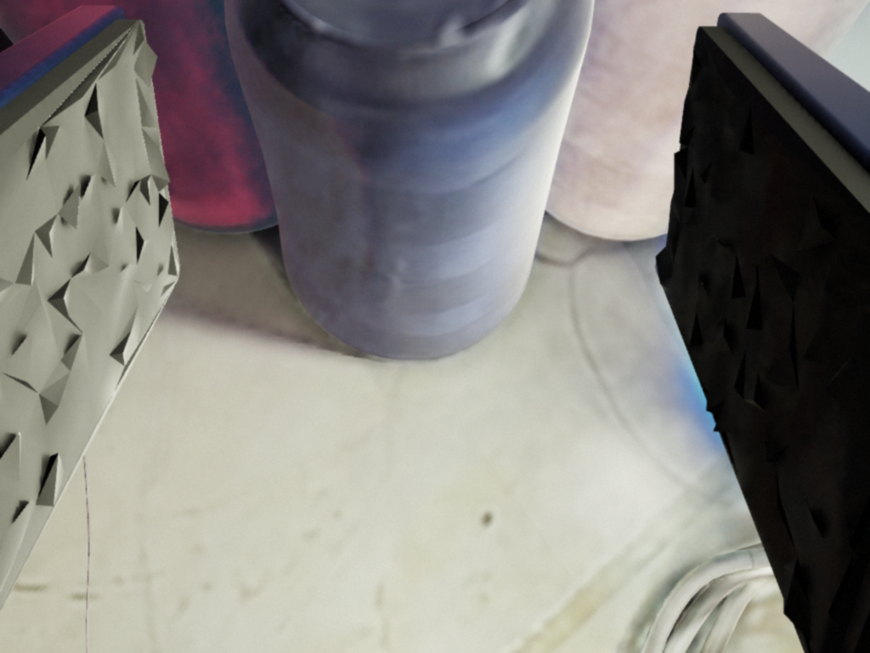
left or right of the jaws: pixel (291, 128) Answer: left
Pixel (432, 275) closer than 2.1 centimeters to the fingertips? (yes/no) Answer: no
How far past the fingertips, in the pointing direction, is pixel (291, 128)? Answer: about 0.6 centimeters
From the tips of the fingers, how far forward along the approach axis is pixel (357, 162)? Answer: about 0.5 centimeters
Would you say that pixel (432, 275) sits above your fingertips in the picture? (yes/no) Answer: no
